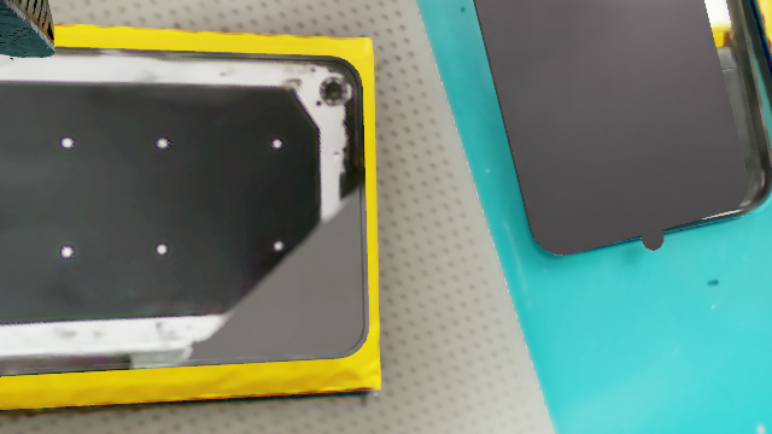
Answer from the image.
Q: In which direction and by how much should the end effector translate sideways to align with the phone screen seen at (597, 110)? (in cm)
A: For the phone screen seen at (597, 110): 12.6 cm to the right.
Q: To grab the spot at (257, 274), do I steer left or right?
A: Right, I think.
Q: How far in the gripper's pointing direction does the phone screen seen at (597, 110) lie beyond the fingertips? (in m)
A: The phone screen seen at (597, 110) is 0.067 m ahead.
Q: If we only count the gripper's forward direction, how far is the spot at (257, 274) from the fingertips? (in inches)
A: About 1.1 in along the axis.
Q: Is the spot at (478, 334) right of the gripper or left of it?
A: From what I can see, right.
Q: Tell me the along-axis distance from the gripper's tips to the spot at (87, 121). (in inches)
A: Roughly 0.6 in.
